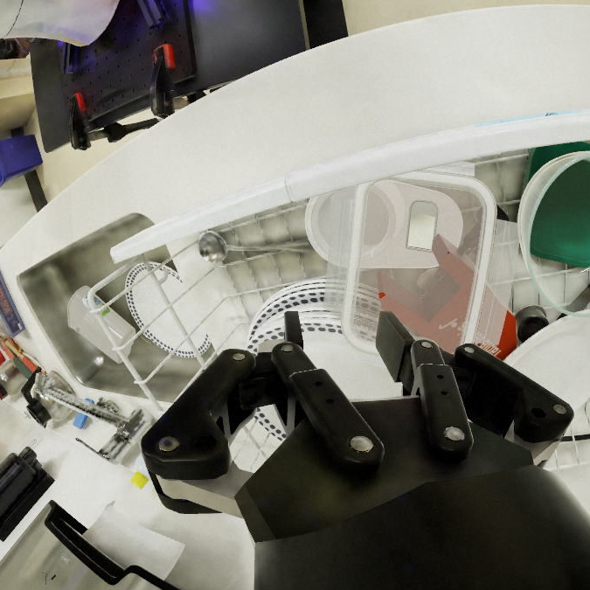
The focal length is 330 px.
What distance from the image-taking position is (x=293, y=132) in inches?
12.76

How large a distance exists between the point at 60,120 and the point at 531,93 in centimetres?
74.4

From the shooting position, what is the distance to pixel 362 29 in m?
0.837

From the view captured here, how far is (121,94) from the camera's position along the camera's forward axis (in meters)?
0.392

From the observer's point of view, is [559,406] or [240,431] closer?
[559,406]

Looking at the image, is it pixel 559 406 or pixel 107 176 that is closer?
pixel 559 406

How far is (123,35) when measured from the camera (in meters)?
0.338

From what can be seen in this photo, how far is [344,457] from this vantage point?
6.9 cm

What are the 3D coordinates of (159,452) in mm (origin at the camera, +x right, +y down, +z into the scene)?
(-34, 40, 72)

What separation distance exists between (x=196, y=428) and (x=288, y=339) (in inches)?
2.44

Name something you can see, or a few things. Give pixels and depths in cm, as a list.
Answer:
- white wire dish rack [232,204]: 23.8 cm
- sink faucet spout [48,384]: 60.0 cm

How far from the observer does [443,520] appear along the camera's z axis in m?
0.035

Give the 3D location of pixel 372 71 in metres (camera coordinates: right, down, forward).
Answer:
(0.077, -0.219, 0.265)

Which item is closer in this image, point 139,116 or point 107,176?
point 107,176

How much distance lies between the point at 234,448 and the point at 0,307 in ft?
2.949

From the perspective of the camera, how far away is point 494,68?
0.221 m

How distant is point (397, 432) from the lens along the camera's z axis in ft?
0.279

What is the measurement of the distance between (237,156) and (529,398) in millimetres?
365
